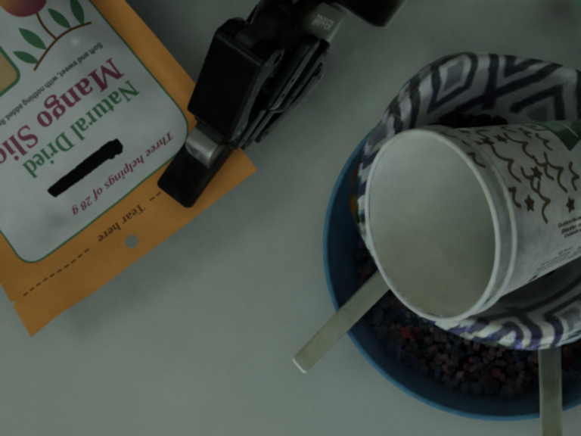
Q: camera to the surface at (88, 387) distance pls
[A] 38.1 cm [B] 73.8 cm
A: B
Q: Let me know the depth of the pale utensil handle at (353, 305).
[A] 66.8 cm [B] 37.0 cm
A: A
Q: Depth estimate for the surface at (254, 30), please.
[A] 60.8 cm [B] 489.5 cm [C] 244.2 cm [D] 121.8 cm
A: A
Q: How far is the surface at (184, 235) from me, looking through this camera?
[A] 19.1 cm [B] 9.6 cm [C] 75.4 cm [D] 37.9 cm
A: C
Q: Distance from camera to the surface at (92, 384): does it exceed 170 cm?
[A] Yes [B] No
A: B
Q: What distance separates the surface at (231, 132) from the camera?
[A] 14.5 cm [B] 23.7 cm [C] 63.2 cm [D] 38.7 cm
A: C
Q: How far is the surface at (575, 7) from me, looking through this camera?
[A] 108.4 cm [B] 77.0 cm
A: B
Q: camera to the surface at (431, 115) distance pls
[A] 67.6 cm [B] 126.0 cm
A: A
